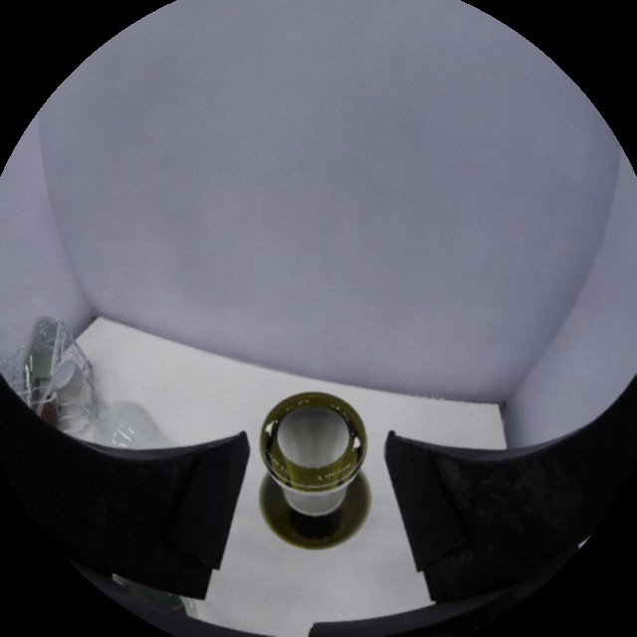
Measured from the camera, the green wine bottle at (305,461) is 10 cm away.
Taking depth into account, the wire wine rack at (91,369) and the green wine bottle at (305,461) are 63 cm apart.
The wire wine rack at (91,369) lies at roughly 39 cm from the camera.
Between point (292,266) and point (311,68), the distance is 25 cm.
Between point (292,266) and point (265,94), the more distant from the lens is point (292,266).
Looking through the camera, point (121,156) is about 23 cm away.
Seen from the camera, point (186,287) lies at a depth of 38 cm.
